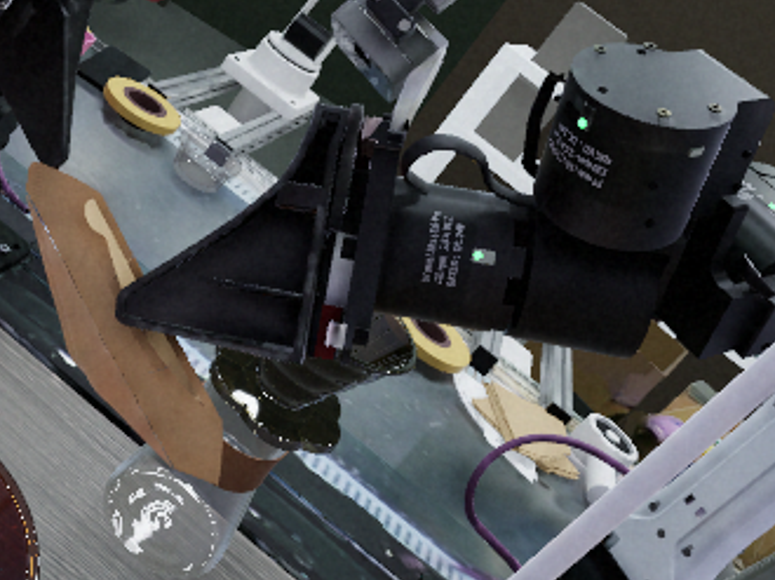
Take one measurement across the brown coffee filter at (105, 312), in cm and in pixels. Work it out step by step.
True span ≈ 15.2 cm
Edges: (28, 167), (193, 476)
Span in pixels = √((193 − 28)² + (476 − 167)²) = 350 px
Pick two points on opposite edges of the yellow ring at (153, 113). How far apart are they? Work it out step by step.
True span ≈ 10.0 cm
Edges: (105, 83), (175, 130)
Span in pixels = √((175 − 105)² + (130 − 83)²) = 84 px
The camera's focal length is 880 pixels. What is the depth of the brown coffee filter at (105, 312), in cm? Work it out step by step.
Distance = focal length × true span / span in pixels = 880 × 15.2 / 350 = 38.2 cm
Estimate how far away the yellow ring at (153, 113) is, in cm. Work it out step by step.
Distance = focal length × true span / span in pixels = 880 × 10.0 / 84 = 104.8 cm
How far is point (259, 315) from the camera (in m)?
0.355
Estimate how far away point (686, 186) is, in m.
0.299
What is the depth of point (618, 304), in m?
0.332
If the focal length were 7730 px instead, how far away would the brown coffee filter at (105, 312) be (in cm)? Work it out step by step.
Distance = focal length × true span / span in pixels = 7730 × 15.2 / 350 = 335.7 cm
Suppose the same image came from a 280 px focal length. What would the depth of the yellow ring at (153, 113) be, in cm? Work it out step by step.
Distance = focal length × true span / span in pixels = 280 × 10.0 / 84 = 33.3 cm
